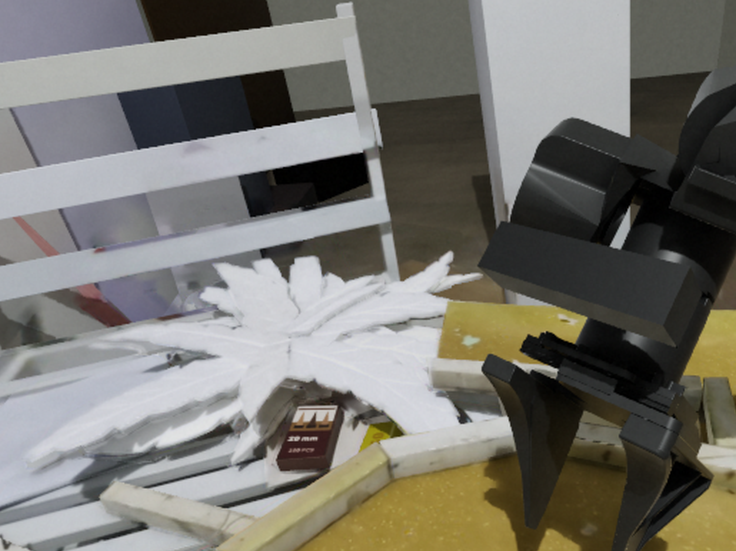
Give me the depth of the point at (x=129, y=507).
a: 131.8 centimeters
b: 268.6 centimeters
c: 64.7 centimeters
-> c
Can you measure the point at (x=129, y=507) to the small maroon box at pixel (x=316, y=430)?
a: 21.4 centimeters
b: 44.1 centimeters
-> a
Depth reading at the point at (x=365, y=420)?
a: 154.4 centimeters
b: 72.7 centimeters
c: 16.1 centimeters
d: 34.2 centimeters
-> b
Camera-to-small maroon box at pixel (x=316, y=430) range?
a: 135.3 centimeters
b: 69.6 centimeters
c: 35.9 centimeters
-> b
